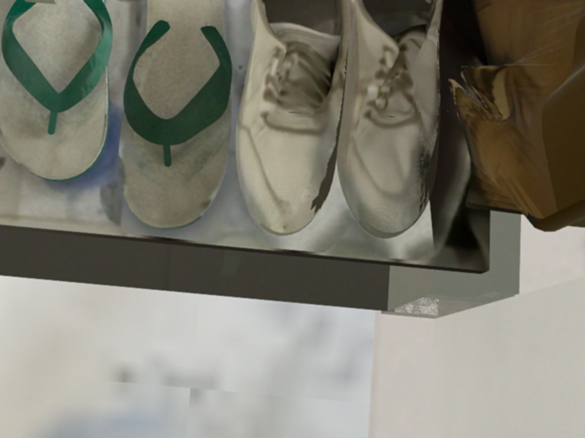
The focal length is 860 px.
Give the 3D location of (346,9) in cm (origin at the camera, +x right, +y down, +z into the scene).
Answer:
(5.1, -19.8, 81.4)

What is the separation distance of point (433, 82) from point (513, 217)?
25.7 cm

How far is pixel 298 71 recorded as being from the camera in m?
0.81

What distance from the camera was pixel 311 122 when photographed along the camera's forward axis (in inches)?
31.65

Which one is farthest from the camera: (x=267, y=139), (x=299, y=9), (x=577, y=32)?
(x=299, y=9)

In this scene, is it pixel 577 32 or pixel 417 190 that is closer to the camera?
pixel 577 32

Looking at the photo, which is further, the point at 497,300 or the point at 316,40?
the point at 497,300

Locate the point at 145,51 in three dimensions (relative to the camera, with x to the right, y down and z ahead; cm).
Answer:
(-14.8, -16.9, 85.7)

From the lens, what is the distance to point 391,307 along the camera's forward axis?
1.27 meters

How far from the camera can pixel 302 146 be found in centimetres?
80.5

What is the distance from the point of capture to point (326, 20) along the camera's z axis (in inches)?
34.35

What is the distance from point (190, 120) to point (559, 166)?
34.9 cm

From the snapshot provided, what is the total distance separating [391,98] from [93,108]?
0.941 ft

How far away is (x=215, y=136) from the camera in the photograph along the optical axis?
2.784 feet

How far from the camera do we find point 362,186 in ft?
2.72

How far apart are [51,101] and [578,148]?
467 mm

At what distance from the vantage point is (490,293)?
3.345ft

